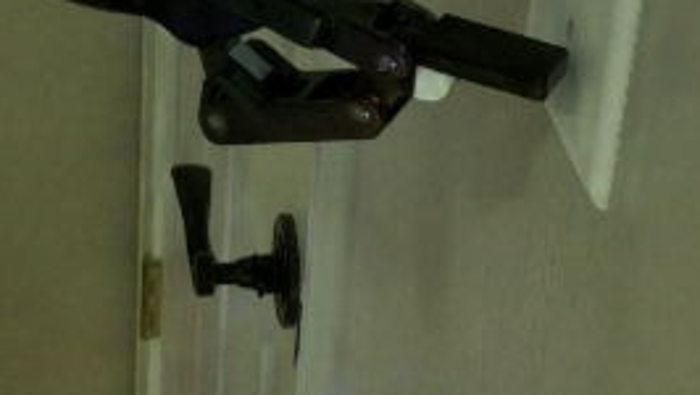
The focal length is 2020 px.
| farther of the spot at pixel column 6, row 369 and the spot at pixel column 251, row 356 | The spot at pixel column 6, row 369 |
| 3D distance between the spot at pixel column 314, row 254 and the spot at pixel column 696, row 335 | 48.9 cm |
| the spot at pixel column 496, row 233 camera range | 66.9 cm |
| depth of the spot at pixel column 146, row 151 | 201.1 cm |
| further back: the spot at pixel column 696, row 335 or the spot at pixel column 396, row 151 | The spot at pixel column 396, row 151 |
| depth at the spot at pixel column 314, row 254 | 95.8 cm |
